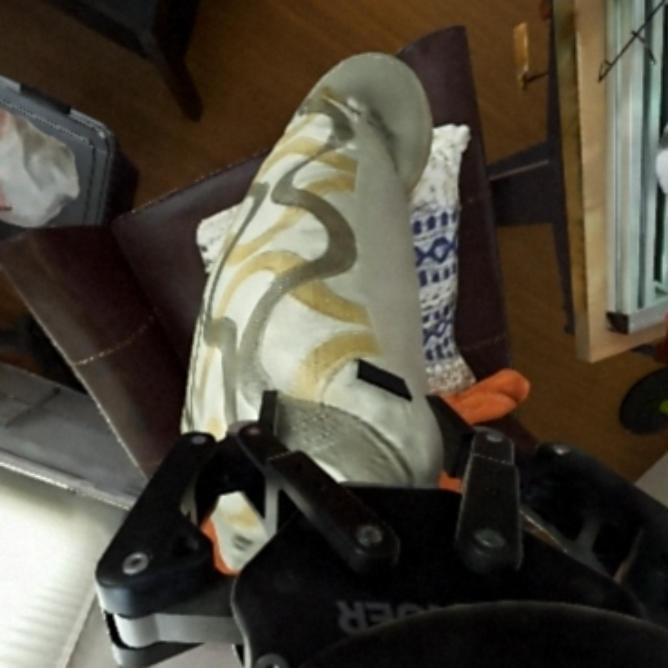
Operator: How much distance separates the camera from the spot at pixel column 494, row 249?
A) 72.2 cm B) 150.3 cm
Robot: A
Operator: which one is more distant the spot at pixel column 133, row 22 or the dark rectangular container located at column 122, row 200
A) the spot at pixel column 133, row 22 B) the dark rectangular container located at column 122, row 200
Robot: B
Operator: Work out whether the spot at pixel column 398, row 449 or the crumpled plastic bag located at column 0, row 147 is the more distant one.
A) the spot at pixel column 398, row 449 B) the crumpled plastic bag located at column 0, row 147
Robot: B
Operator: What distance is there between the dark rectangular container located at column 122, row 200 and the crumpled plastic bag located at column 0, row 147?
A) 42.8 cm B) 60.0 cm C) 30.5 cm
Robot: C
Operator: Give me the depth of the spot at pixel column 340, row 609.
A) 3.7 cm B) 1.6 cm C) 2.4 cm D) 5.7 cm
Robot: D
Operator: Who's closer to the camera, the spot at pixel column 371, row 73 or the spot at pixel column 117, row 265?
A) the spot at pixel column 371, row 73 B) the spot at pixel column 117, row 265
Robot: A
